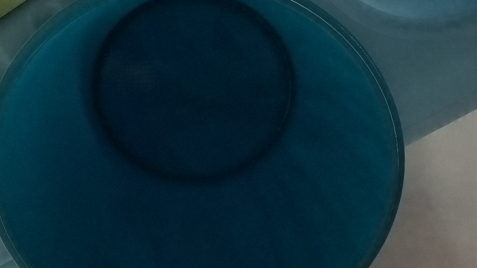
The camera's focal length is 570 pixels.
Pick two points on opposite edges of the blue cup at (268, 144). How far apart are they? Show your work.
Physical size ≈ 5.4 cm
Opposite edges: (66, 6), (391, 228)
Size in the image = √((391 - 66)² + (228 - 6)²) = 394 px
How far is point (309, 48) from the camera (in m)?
0.100
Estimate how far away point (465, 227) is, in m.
0.249
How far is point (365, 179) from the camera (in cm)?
8.8
